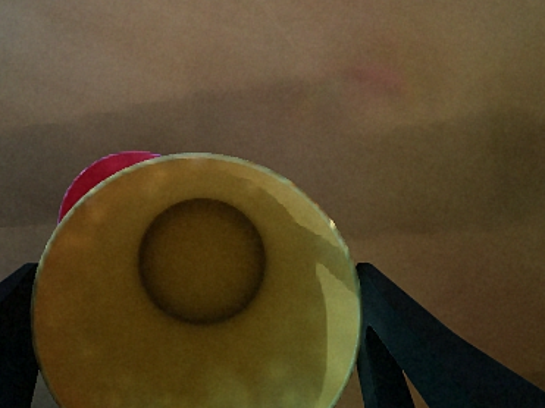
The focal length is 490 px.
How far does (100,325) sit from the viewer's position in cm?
13.9

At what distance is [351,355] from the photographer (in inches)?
4.52

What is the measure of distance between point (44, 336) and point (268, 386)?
63mm

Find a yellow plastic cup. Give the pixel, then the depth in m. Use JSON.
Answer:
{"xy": [209, 281], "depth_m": 0.190}

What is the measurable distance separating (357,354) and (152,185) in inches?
2.65

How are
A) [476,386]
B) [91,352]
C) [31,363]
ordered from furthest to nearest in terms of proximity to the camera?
[91,352] → [31,363] → [476,386]

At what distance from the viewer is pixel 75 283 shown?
0.12 m

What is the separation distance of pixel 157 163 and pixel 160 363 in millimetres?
78

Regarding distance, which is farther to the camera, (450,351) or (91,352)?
(91,352)

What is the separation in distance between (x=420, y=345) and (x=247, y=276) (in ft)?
0.37

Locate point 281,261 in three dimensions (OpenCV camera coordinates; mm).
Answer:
(3, 21, 172)

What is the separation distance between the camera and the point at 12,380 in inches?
3.85

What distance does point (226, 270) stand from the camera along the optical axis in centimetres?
19.1

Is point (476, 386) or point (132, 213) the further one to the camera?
point (132, 213)

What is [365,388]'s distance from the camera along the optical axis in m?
0.11

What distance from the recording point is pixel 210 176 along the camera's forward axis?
0.431 ft

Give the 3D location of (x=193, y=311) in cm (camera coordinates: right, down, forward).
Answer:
(-3.2, 4.3, 19.0)

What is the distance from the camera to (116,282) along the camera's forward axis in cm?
16.1
